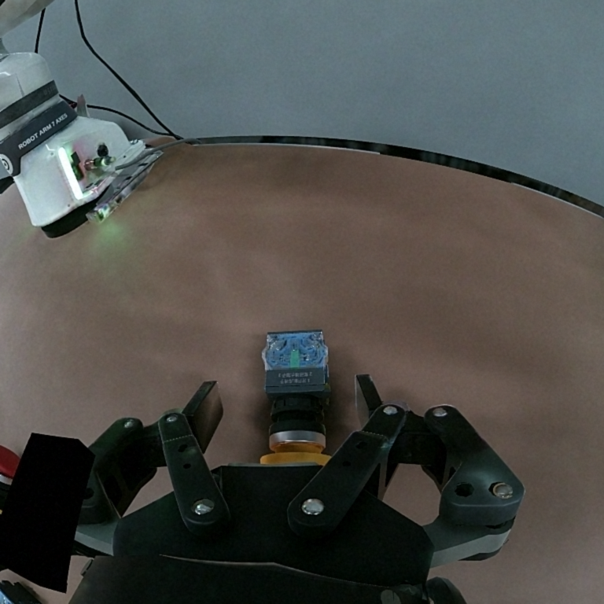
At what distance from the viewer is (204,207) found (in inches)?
12.47

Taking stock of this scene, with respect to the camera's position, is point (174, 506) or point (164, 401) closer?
point (174, 506)

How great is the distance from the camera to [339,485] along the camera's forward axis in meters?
0.065

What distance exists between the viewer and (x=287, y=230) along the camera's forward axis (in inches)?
10.94

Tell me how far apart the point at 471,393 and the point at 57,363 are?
0.332 m

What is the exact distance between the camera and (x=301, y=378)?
156 mm

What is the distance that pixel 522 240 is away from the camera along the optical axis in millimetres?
252

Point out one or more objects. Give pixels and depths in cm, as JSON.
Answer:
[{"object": "button", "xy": [300, 408], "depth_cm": 14.5}]

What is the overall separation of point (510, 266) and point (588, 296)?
0.098 metres

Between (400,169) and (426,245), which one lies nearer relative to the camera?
(426,245)

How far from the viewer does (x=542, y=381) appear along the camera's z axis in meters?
0.165

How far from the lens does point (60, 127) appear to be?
0.252 metres

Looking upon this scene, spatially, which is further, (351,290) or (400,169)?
(400,169)

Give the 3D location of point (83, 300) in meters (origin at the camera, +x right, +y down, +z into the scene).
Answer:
(-0.219, -0.002, 0.249)

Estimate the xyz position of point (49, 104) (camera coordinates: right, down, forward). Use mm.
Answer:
(-317, -247, 225)

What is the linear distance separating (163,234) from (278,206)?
0.127 meters

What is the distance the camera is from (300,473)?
8.2cm

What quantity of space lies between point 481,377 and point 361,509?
0.154 meters
